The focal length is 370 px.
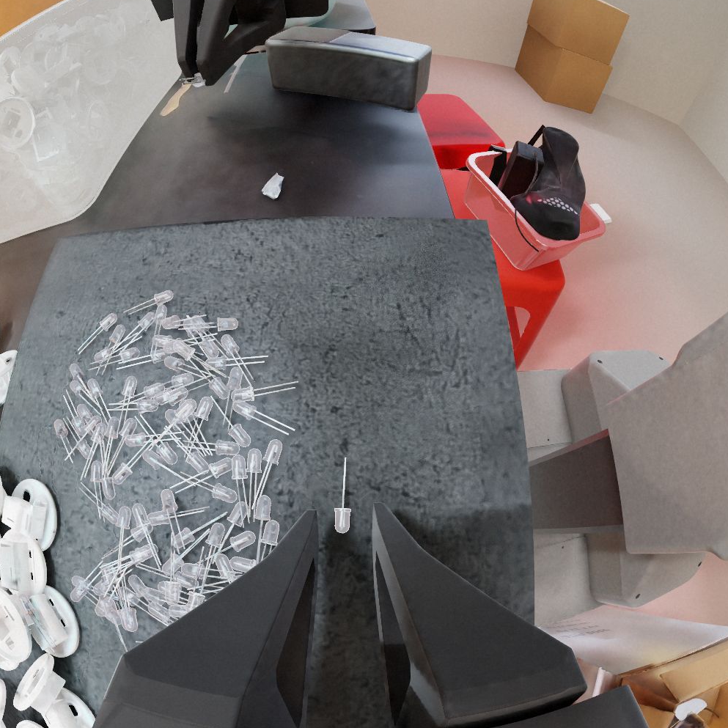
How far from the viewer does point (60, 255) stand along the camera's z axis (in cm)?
16.0

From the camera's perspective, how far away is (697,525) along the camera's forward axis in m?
0.20

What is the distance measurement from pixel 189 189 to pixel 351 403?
17.5 centimetres

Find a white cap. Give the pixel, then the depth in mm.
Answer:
(64, 649), 85 mm

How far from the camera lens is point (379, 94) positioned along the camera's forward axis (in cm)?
23.8

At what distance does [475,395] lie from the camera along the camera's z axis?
0.462 feet

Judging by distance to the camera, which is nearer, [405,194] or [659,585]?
[405,194]

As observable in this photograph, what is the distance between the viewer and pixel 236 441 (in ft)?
0.43

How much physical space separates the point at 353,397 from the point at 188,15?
0.525 ft

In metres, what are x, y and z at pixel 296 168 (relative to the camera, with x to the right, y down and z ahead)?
(-0.042, -0.123, 0.210)

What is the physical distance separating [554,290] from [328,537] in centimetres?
57.6

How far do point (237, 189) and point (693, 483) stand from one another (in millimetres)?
400

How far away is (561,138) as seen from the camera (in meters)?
0.49

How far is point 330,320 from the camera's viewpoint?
0.506 ft

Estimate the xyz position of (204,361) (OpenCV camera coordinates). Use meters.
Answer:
(-0.062, -0.001, 0.137)

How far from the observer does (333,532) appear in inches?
4.74

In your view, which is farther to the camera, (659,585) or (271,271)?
(659,585)

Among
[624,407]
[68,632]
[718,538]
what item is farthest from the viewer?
[624,407]
